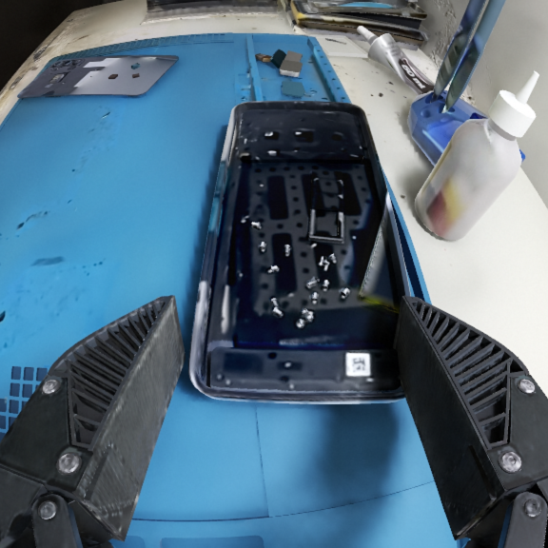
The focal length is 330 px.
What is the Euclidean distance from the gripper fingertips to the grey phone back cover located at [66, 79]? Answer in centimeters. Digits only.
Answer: 29.8
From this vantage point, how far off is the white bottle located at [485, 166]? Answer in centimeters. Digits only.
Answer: 12.6
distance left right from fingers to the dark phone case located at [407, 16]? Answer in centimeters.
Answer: right 12.8
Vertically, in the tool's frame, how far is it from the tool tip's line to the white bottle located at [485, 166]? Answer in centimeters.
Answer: up 5.2
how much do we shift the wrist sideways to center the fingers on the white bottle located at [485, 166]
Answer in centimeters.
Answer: right 8.4
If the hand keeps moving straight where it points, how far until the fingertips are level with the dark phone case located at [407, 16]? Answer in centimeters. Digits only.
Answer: 26.9
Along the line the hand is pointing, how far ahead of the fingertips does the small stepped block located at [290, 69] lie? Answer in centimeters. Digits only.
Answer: 18.3
